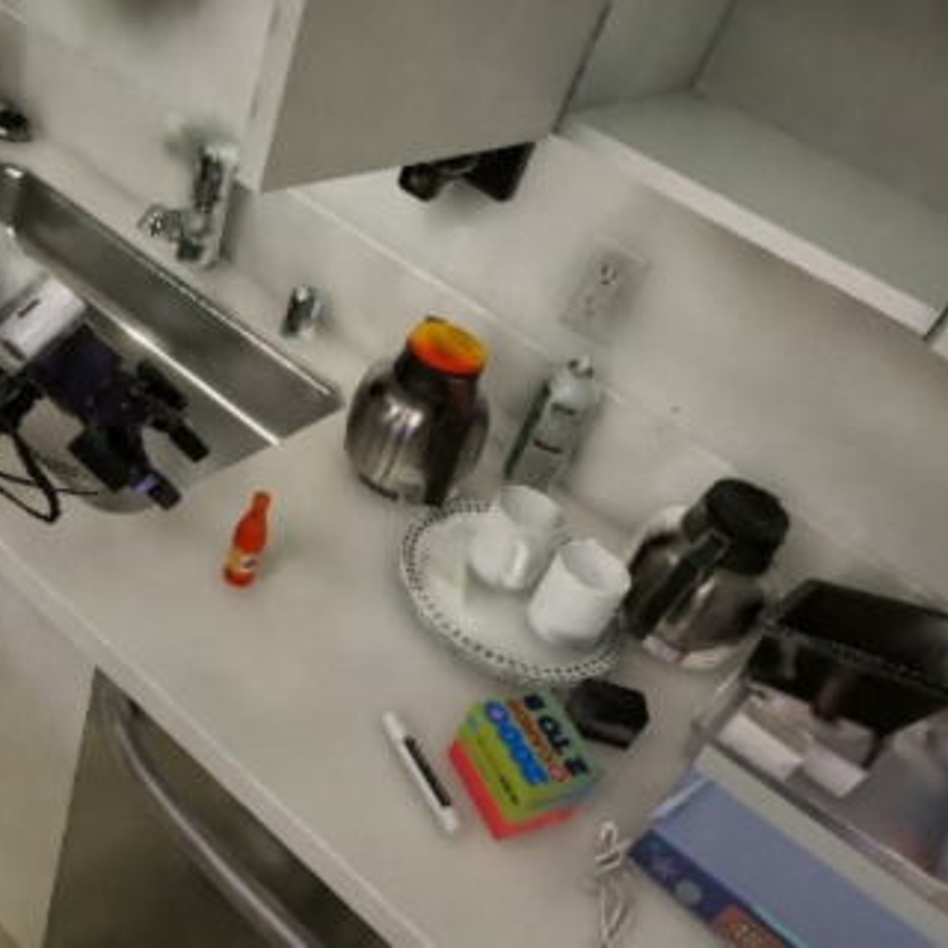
How wide is the white mug at (x=591, y=602), so I know how far to open the claw? Roughly is fine. 3 inches
Looking at this photo, what's the depth of the blue box at (x=795, y=887)? Roughly is fine. 32 inches
What's the span of the white mug at (x=591, y=602) along its longest direction? Roughly is fine. 5 inches
Please tell me the depth of the white mug at (x=591, y=602) as seen from the camera. Roughly is fine. 38 inches
Where along the depth axis is the thermos carafe at (x=688, y=614), counting from the camera? Roughly is fine. 40 inches
